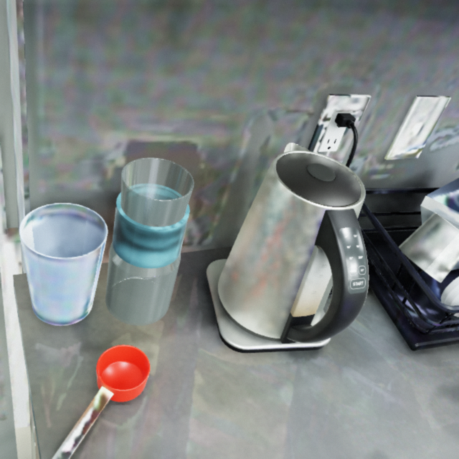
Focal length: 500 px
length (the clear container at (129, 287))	221 mm
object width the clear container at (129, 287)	83 mm
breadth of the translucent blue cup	84 mm
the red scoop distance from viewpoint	594 mm
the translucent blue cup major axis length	154 mm
